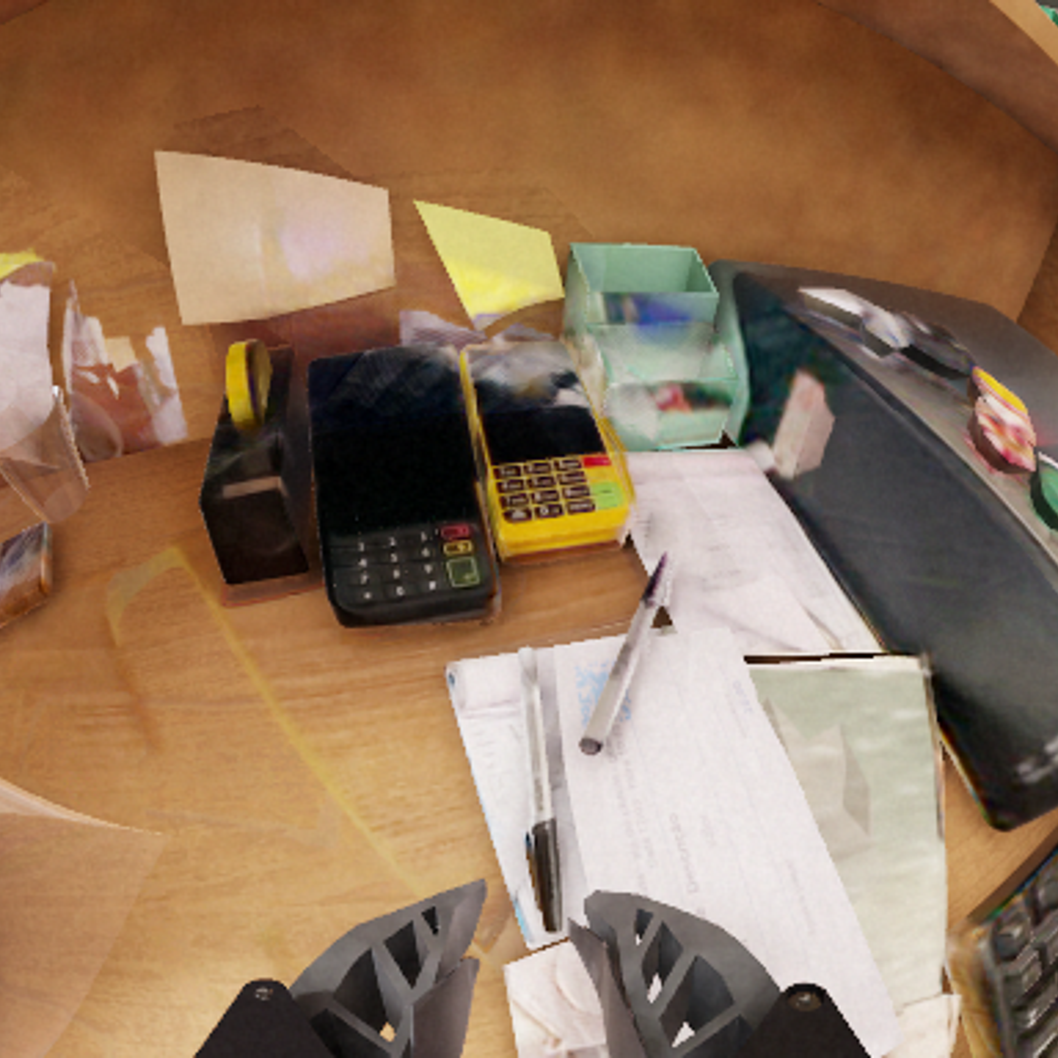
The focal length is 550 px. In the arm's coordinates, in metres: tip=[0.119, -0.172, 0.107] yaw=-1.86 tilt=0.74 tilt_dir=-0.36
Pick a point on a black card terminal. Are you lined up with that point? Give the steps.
Black card terminal: at (406, 403)
Spot straight below the gripper: (524, 924)
Error right in the picture ~ -0.068 m
Error up in the picture ~ 0.229 m
Picture right, in the arm's axes = (cos(yaw), sin(yaw)) = (cos(-1.86), sin(-1.86)) = (-0.285, -0.958)
Picture up, in the arm's axes = (-sin(yaw), cos(yaw)) = (0.958, -0.285)
Move = error right * picture right + error up * picture up = -0.068 * (-0.285, -0.958) + 0.229 * (0.958, -0.285) = (0.239, 0.000) m
New position = tip + move = (0.119, -0.172) + (0.239, 0.000) = (0.358, -0.172) m
Distance to move = sqrt(0.239**2 + 0.000**2) = 0.239 m
Lined up (within 0.02 m)? 0.239 >= 0.02, so no
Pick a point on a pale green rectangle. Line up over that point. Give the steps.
Pale green rectangle: at (888, 745)
Spot straight below the gripper: (524, 924)
Error right in the picture ~ 0.152 m
Error up in the picture ~ 0.056 m
Picture right, in the arm's axes = (cos(yaw), sin(yaw)) = (cos(-1.86), sin(-1.86)) = (-0.285, -0.958)
Picture up, in the arm's axes = (-sin(yaw), cos(yaw)) = (0.958, -0.285)
Move = error right * picture right + error up * picture up = 0.152 * (-0.285, -0.958) + 0.056 * (0.958, -0.285) = (0.010, -0.162) m
New position = tip + move = (0.119, -0.172) + (0.010, -0.162) = (0.129, -0.334) m
Distance to move = sqrt(0.010**2 + (-0.162)**2) = 0.162 m
Lined up already (within 0.02 m)? 0.162 >= 0.02, so no
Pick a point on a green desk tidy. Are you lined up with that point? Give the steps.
Green desk tidy: at (635, 315)
Spot straight below the gripper: (524, 924)
Error right in the picture ~ 0.058 m
Error up in the picture ~ 0.304 m
Picture right, in the arm's axes = (cos(yaw), sin(yaw)) = (cos(-1.86), sin(-1.86)) = (-0.285, -0.958)
Picture up, in the arm's axes = (-sin(yaw), cos(yaw)) = (0.958, -0.285)
Move = error right * picture right + error up * picture up = 0.058 * (-0.285, -0.958) + 0.304 * (0.958, -0.285) = (0.275, -0.142) m
New position = tip + move = (0.119, -0.172) + (0.275, -0.142) = (0.394, -0.314) m
Distance to move = sqrt(0.275**2 + (-0.142)**2) = 0.309 m
Lined up (within 0.02 m)? 0.309 >= 0.02, so no
